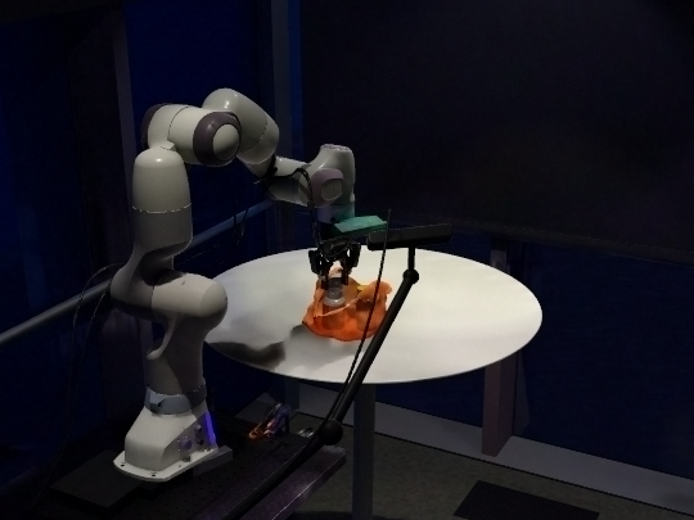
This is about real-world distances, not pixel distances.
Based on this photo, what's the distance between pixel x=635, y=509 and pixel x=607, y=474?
0.21 m

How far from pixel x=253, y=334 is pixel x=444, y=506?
1.46 m

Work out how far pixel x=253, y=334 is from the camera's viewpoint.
2.49 m

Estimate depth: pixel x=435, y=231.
2.04 m

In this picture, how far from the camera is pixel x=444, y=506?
3.64 m

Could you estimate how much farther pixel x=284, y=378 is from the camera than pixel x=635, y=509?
0.60 m

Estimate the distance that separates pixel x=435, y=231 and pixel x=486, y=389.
1.91 m

